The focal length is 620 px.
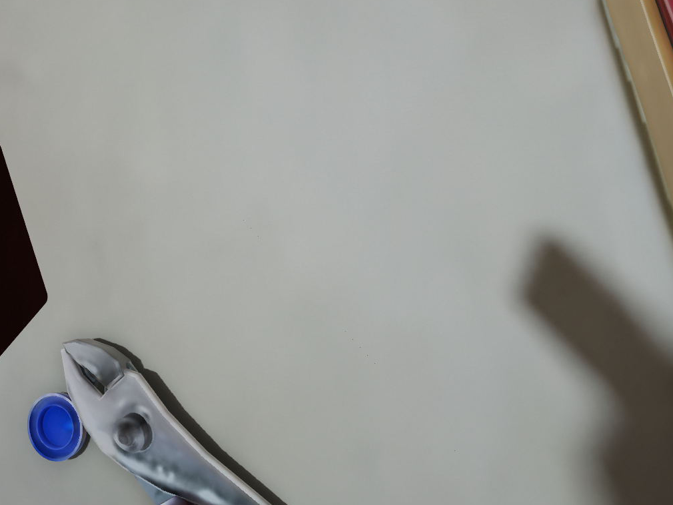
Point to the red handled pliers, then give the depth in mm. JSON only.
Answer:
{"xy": [170, 476], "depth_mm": 249}

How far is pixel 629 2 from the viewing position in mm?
176

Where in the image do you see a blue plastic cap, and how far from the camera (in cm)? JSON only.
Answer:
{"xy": [55, 435], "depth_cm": 27.7}

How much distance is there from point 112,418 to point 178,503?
45 millimetres

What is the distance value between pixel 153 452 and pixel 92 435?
0.096 ft

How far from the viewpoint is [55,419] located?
27.7 centimetres

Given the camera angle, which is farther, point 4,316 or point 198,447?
point 198,447

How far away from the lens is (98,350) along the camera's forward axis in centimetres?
25.8

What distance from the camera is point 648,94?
7.39 inches

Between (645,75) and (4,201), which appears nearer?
(4,201)

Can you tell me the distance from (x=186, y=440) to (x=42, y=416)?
7.9cm

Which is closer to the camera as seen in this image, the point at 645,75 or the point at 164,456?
the point at 645,75

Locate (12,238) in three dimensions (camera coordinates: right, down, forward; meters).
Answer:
(-0.041, -0.002, 0.078)

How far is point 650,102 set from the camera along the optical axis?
18.8 cm

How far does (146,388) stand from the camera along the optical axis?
253 millimetres

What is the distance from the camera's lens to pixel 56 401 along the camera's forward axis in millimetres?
277

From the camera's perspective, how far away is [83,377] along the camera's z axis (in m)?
0.264

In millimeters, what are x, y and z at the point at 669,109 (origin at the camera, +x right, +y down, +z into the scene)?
(91, -39, 169)

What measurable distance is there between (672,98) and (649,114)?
3.3 cm
